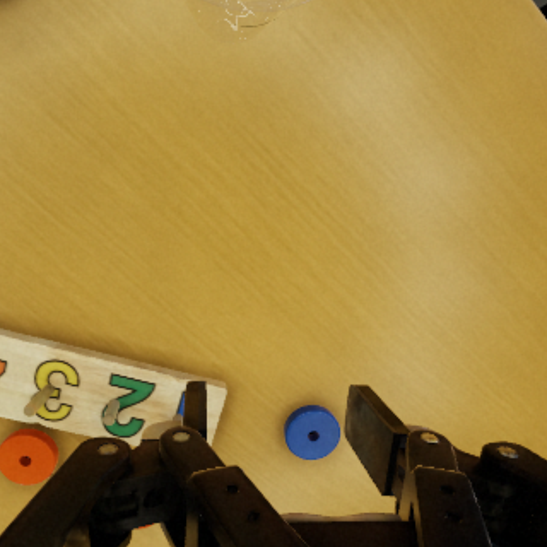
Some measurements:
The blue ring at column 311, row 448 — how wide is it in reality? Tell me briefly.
4 cm wide.
